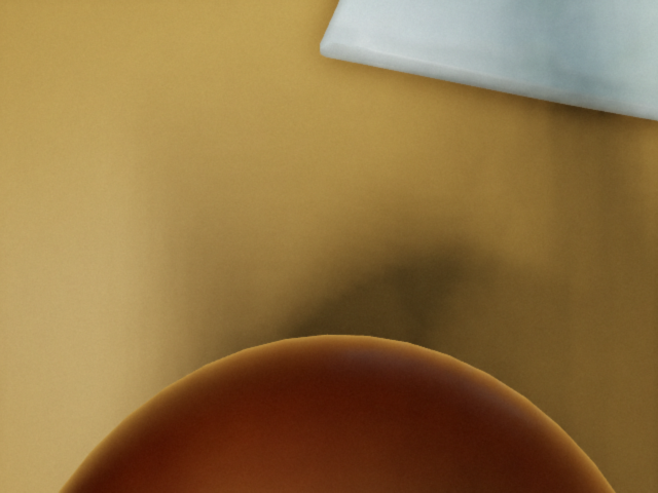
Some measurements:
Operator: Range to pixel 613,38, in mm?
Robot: 148 millimetres.
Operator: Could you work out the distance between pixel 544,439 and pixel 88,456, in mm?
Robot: 51 millimetres.
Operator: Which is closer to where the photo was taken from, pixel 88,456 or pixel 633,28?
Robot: Pixel 88,456.
